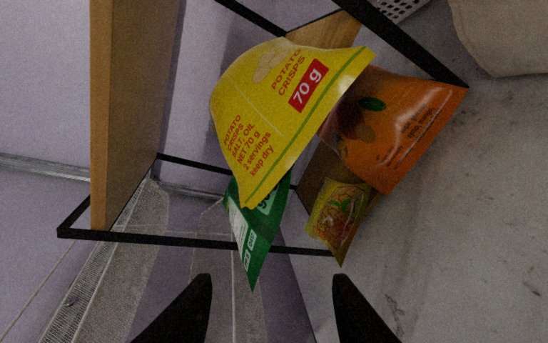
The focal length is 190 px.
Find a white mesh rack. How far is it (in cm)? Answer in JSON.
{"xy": [75, 336], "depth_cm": 16.9}
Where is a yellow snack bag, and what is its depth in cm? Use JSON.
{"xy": [296, 86], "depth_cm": 15.4}
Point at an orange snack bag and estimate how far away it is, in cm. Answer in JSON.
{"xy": [368, 117], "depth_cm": 23.6}
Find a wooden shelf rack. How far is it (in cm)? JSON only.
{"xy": [138, 71], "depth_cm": 18.2}
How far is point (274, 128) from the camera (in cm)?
16.6
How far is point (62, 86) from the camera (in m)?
0.39
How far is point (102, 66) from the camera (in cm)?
13.2
